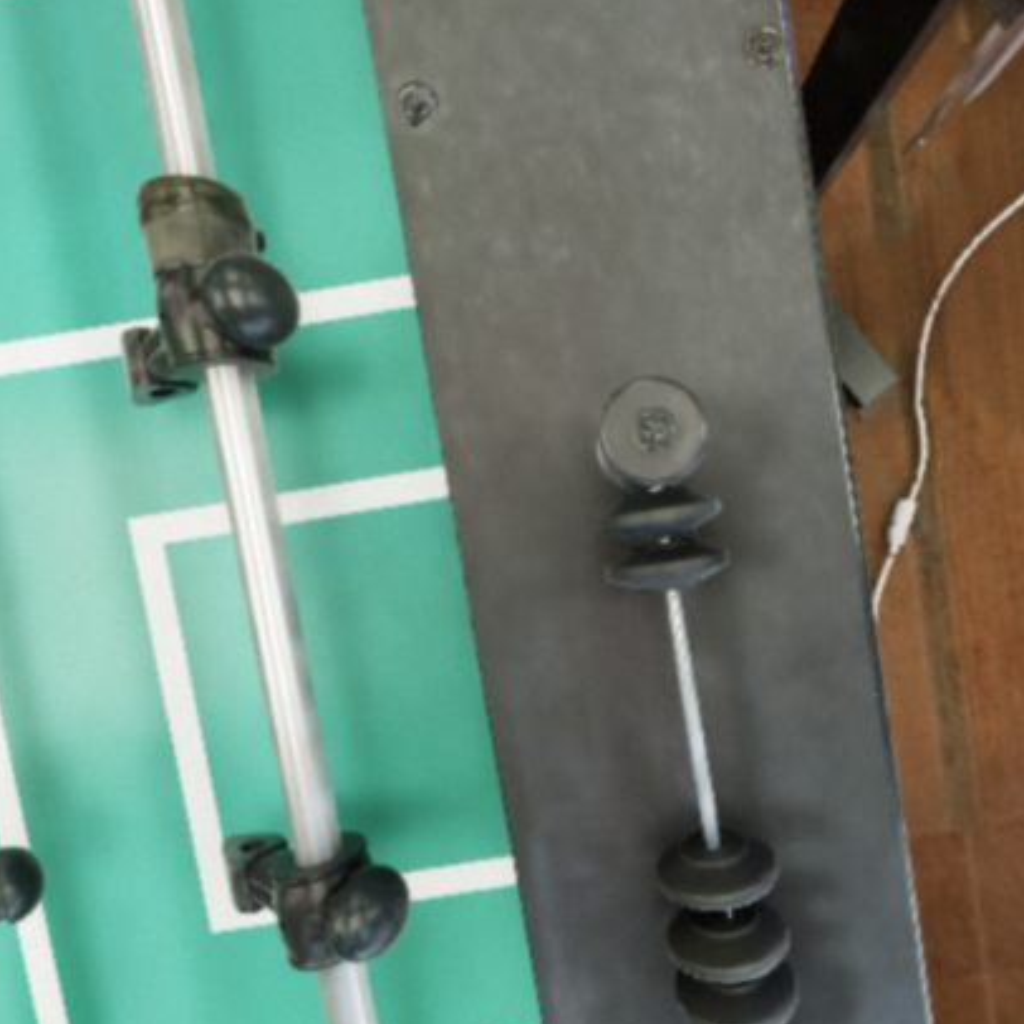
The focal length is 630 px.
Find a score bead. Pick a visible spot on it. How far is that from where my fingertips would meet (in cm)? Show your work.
Where the fingertips would meet: at (619, 1016), depth ≈ 7.0 cm
Score bead: at (732, 936), depth ≈ 15.9 cm
Ahead = object depth - fingertip depth = 15.9 - 7.0 = 8.9 cm
Right of the fingertips ≈ 3.1 cm
Down from the fingertips ≈ 4.5 cm
Straight-line distance = √(ahead² + right² + down²) = √(8.9² + 3.1² + 4.5²) = 10.4 cm
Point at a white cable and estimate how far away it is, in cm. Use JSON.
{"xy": [906, 513], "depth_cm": 102.1}
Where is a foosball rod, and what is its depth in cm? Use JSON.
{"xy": [225, 308], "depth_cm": 19.2}
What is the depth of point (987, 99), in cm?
100.1
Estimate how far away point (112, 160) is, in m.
0.289
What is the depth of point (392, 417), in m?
0.295
